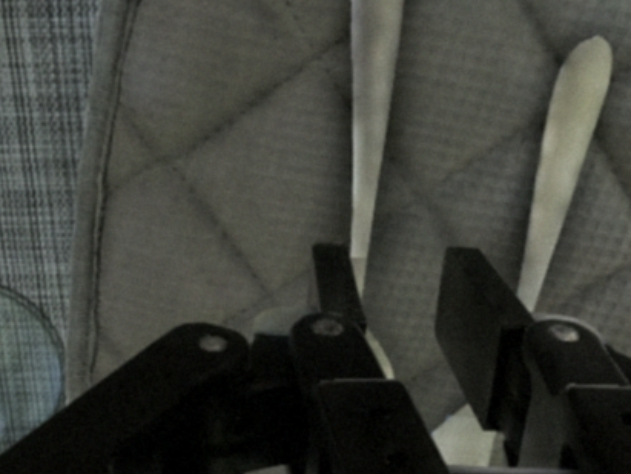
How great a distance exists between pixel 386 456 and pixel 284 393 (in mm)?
34

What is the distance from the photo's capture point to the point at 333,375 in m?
0.113

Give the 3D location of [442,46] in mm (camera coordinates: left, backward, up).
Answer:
(-33, -221, 51)

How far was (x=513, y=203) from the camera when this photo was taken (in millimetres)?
239

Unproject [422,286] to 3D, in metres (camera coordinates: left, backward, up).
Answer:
(-0.032, -0.249, -0.015)

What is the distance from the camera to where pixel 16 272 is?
0.367m

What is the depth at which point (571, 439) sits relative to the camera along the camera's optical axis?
0.104 m

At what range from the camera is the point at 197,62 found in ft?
0.710

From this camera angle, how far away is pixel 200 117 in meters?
0.223

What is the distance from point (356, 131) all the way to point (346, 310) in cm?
9.2

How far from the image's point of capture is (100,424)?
3.86 inches

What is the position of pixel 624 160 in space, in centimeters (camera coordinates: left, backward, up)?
(-8.6, -23.9, 2.2)

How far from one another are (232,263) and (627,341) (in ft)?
0.414

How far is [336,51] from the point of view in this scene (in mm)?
221

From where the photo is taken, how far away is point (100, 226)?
235 millimetres
